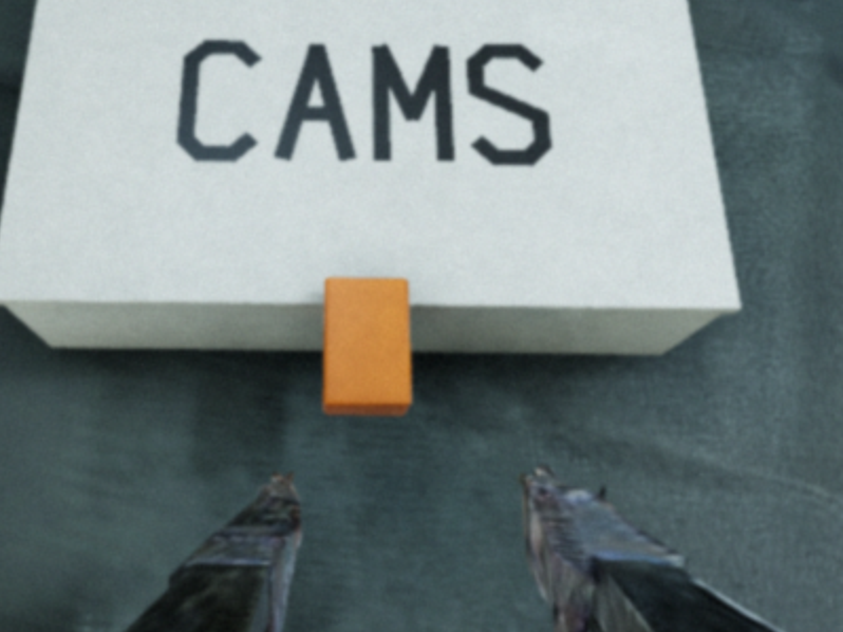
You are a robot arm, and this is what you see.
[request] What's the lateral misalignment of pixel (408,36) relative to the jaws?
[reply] Right: 0.2 inches.
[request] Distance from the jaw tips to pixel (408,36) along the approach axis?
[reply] 4.0 inches.
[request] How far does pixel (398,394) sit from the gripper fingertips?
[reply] 0.9 inches.
